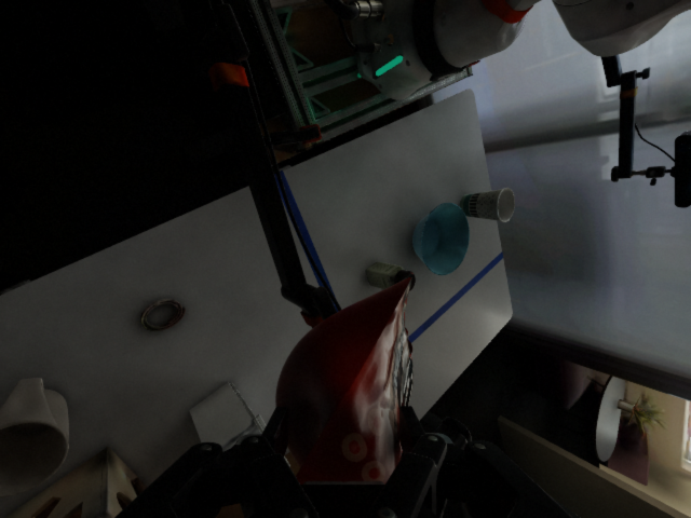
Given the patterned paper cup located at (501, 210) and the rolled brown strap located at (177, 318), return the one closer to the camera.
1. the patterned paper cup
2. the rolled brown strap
2. the rolled brown strap
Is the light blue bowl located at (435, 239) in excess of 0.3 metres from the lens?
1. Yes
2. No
1. Yes
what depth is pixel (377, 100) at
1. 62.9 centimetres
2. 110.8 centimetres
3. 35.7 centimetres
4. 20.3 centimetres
1. 62.9 centimetres
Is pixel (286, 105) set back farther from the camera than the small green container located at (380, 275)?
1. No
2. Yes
1. No
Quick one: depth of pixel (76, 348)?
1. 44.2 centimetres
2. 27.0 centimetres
1. 44.2 centimetres
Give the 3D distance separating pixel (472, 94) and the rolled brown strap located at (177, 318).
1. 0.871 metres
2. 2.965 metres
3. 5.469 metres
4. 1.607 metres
1. 0.871 metres
